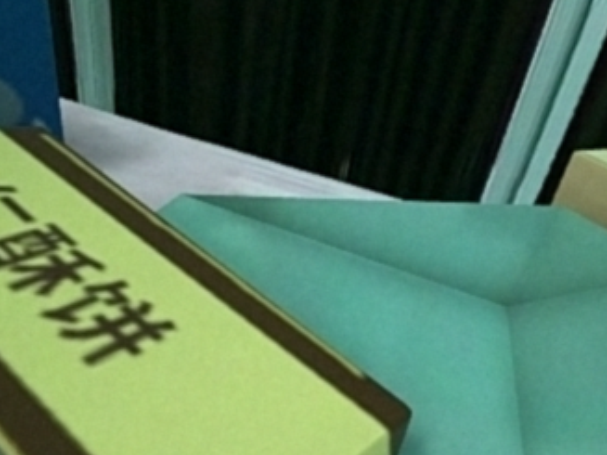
> Depth check: which is nearer the camera, the spot at pixel <594, 214> or the spot at pixel <420, 361>?
the spot at pixel <420, 361>
> From the spot at pixel <437, 285>, how far is the spot at pixel <361, 110>?
40.5 centimetres
> the spot at pixel <437, 285> further than 40 centimetres from cam
(yes/no)
no
> How distant is the spot at pixel <489, 112> from the spot at pixel <342, 223>?
34.9 centimetres
> Camera-wise, the spot at pixel <489, 112> or the spot at pixel <361, 110>, which is closer?
the spot at pixel <489, 112>
